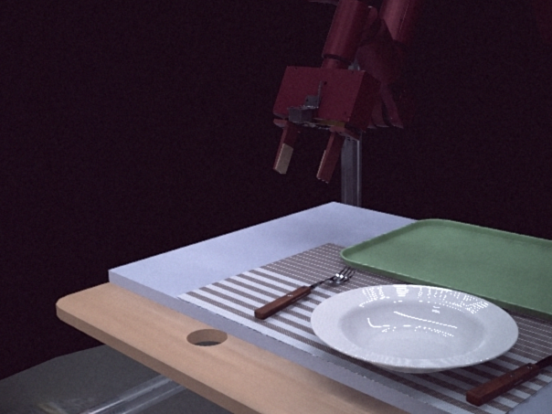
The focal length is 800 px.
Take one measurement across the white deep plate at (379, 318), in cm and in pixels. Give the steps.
Physical size ≈ 21.3 cm
Edge pixels: (311, 328), (517, 328)
Size in pixels = 517 − 311 = 206 px
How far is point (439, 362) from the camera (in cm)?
77.3
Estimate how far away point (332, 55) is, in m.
1.14
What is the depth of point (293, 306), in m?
1.01
